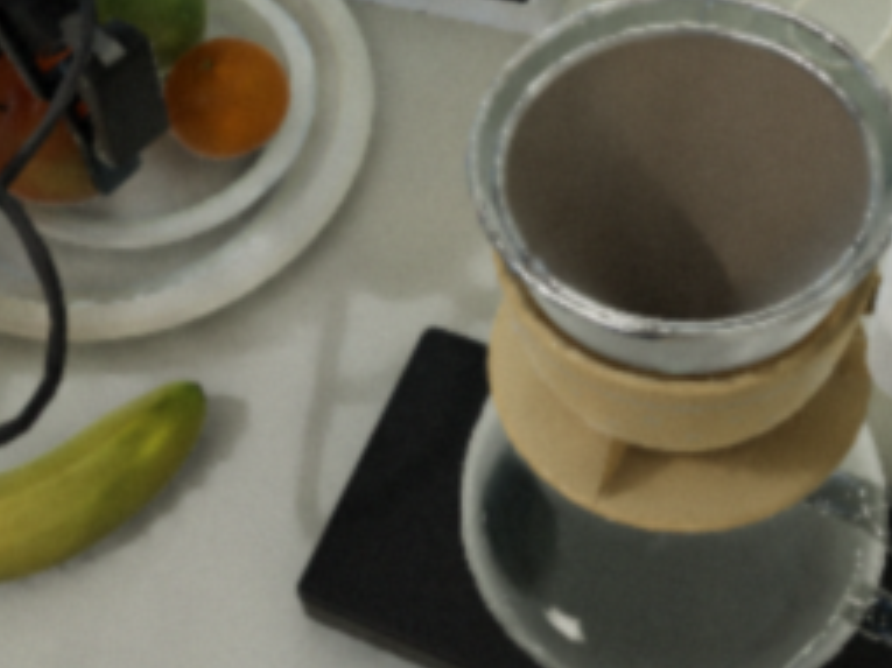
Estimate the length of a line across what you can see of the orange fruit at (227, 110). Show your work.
True size ~ 5.0 cm
Opposite edges: (227, 35), (227, 156)
Size in the image = 156 - 35 = 121 px
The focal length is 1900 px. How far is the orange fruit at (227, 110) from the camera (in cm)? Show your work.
Distance from the camera = focal length * true size / size in the image = 1900 * 5.0 / 121 = 78.5 cm
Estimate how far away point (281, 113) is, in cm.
78.2
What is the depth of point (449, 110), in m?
0.804
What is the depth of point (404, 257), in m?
0.764
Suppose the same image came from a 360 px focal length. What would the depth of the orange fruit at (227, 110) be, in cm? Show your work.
Distance from the camera = focal length * true size / size in the image = 360 * 5.0 / 121 = 14.9 cm
